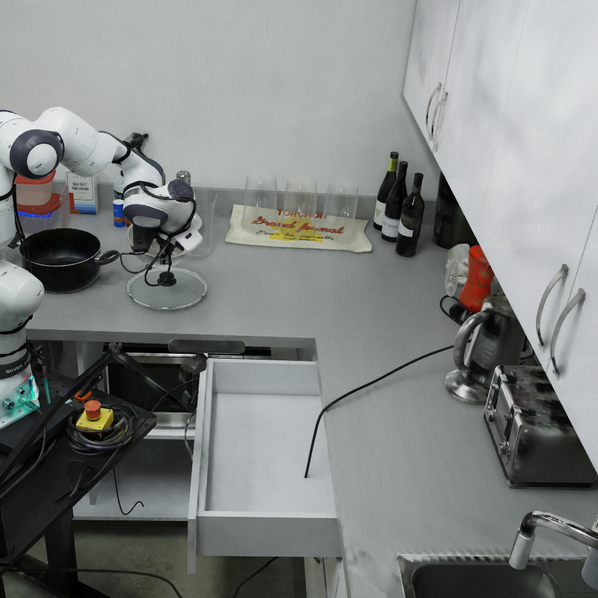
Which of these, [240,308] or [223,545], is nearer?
[223,545]

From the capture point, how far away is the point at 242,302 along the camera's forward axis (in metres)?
2.450

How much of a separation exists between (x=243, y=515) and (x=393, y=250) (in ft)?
4.234

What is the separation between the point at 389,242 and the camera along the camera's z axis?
112.81 inches

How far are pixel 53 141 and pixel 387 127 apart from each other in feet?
4.797

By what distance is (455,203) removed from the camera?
277.7 cm

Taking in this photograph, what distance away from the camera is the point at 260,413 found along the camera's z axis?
2.311m

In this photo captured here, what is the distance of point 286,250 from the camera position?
2.753 metres

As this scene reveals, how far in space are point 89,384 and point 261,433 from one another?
0.500 metres

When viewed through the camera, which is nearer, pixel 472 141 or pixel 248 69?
pixel 472 141

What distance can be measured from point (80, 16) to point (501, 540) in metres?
2.025

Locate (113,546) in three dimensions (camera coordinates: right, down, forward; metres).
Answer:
(-0.648, 0.862, 2.753)

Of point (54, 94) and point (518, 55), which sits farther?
point (54, 94)

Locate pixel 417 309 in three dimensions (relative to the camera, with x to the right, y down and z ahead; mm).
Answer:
(376, 32, 2500)

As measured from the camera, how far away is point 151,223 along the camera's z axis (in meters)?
2.002

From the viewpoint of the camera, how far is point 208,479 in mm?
2072

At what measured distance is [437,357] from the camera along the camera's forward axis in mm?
2289
